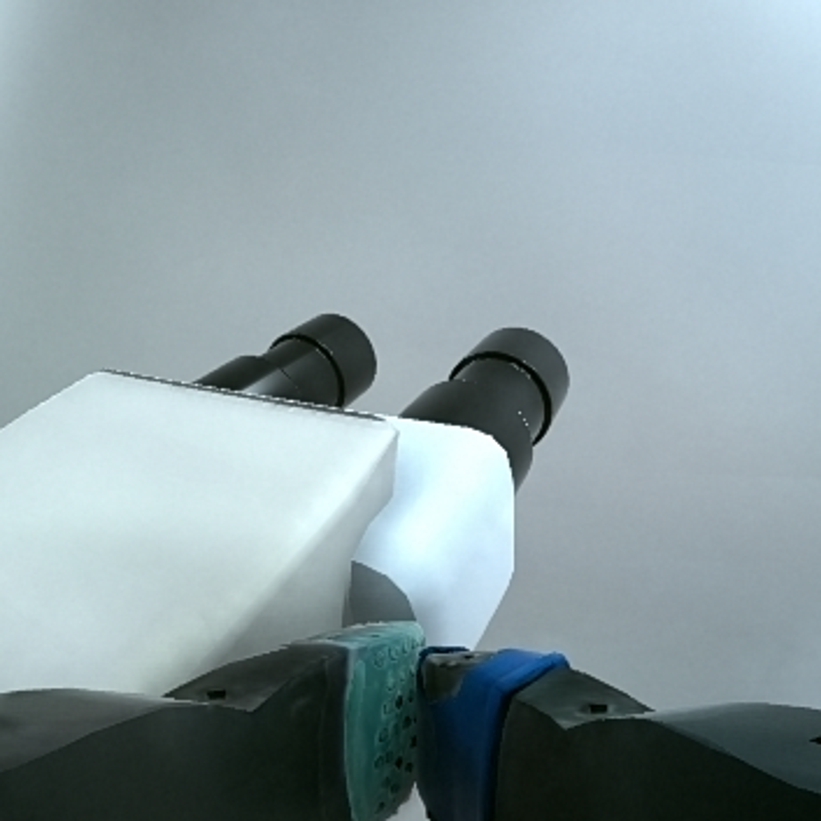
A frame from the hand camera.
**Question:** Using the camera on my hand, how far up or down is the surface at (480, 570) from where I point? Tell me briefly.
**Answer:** Go 1.2 cm up.

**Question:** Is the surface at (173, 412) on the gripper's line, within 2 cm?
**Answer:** no

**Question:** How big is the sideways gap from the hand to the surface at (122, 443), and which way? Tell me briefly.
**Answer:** 4.9 cm left or so.

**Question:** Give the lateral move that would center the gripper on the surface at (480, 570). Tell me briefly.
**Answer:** Approximately 1.1 cm right.

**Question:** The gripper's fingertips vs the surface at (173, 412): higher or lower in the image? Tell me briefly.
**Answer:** The gripper's fingertips are lower in the image.

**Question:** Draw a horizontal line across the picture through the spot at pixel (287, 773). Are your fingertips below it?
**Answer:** No.

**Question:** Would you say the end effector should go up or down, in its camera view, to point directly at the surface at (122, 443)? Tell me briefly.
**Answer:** Go up.

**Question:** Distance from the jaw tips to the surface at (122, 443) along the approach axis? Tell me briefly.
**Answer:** 1.1 cm more.

